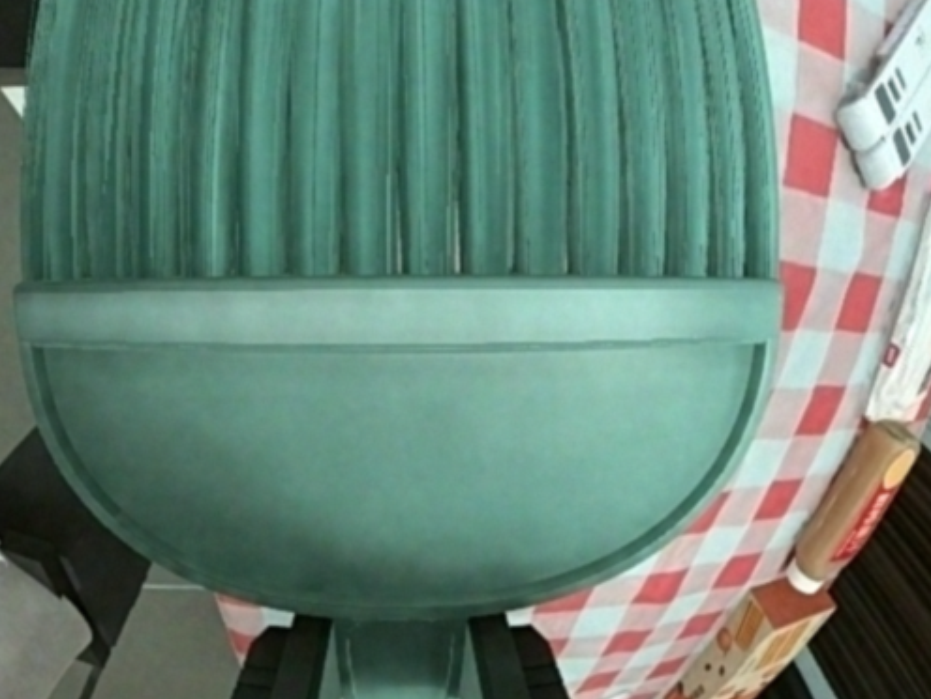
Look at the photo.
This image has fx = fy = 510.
gripper line-up move for the white packet: right 14 inches, up 1 inch
the brown juice bottle at pixel (877, 446) lateral displacement relative to the gripper: right 14 inches
jaw tip to the long white holder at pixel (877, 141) distance: 13 inches
the brown juice bottle at pixel (877, 446) forward distance from tips along the gripper's pointing direction: 7 inches
fingertip advance needed to reach the white packet: 6 inches
